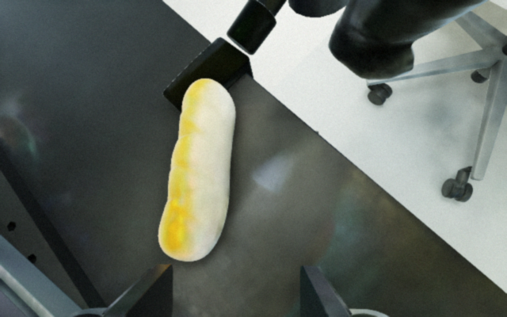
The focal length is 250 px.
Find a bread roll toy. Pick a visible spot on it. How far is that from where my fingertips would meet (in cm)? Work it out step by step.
Where the fingertips would meet: at (236, 288), depth ≈ 10.2 cm
Bread roll toy: at (195, 231), depth ≈ 12.1 cm
Ahead = object depth - fingertip depth = 12.1 - 10.2 = 1.9 cm
Right of the fingertips ≈ -2.1 cm
Down from the fingertips ≈ -1.8 cm
Total distance = √(ahead² + right² + down²) = √(1.9² + (-2.1)² + (-1.8)²) = 3.4 cm
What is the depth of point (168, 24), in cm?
17.7
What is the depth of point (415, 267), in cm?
12.3
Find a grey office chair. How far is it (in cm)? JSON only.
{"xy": [496, 68], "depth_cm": 69.8}
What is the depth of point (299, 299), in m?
0.127
